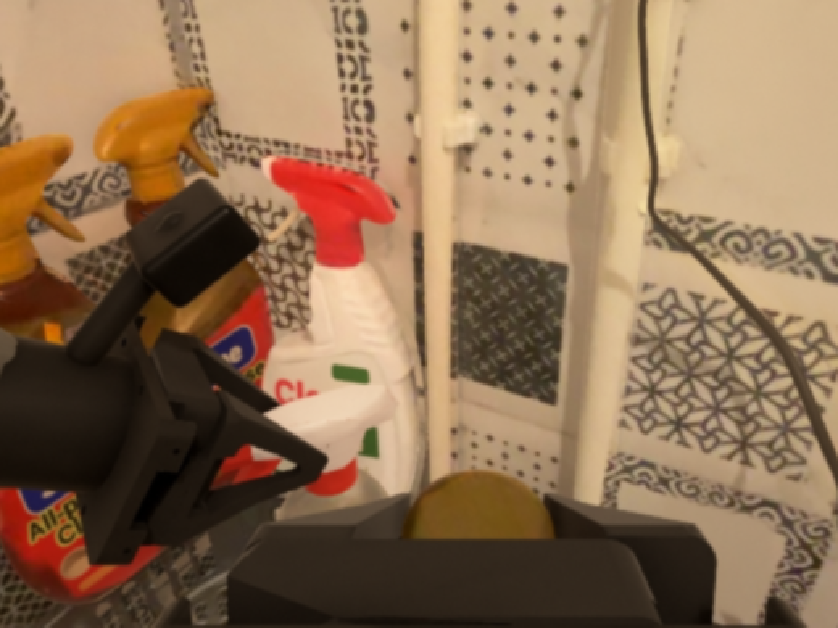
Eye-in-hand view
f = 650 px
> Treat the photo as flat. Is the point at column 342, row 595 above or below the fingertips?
Below.
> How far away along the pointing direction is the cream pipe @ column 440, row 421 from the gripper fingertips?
213 mm.
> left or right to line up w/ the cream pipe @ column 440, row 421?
Left.
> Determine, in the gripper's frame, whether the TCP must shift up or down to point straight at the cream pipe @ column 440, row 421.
Down.
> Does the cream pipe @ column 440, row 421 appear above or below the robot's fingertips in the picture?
Above.
